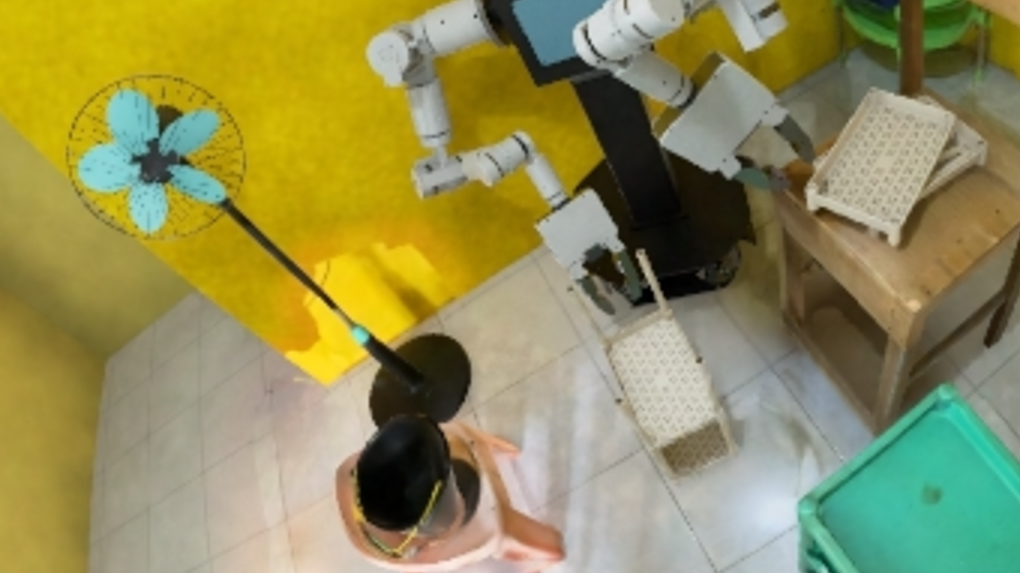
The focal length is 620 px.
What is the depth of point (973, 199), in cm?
96.3
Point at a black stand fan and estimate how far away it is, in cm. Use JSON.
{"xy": [409, 373], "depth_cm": 198.7}
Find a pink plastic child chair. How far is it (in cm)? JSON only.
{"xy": [478, 496], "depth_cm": 145.9}
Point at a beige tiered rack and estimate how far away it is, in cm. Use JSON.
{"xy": [664, 367], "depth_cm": 144.8}
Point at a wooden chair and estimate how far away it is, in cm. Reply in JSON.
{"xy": [1003, 187], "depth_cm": 94.7}
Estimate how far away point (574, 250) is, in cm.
141.4
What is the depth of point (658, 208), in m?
1.70
